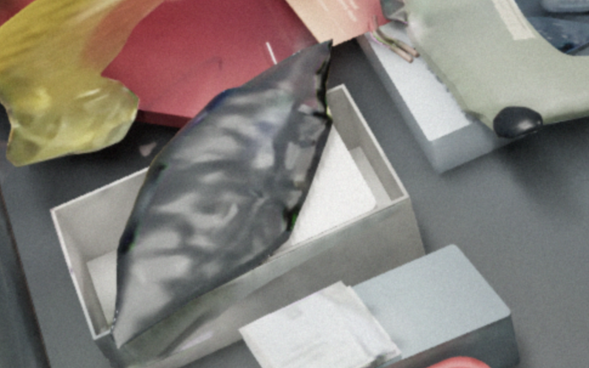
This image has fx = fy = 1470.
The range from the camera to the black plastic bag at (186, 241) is 0.83 m.
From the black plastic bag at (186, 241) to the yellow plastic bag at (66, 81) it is 0.14 m.
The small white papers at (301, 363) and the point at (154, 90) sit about 0.23 m from each other.
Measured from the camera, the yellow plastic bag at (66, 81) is 0.90 m away.
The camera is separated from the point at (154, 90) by 0.94 m.
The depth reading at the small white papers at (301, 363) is 0.80 m.
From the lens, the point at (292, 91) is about 0.87 m away.
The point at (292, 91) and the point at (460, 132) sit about 0.11 m from each other.
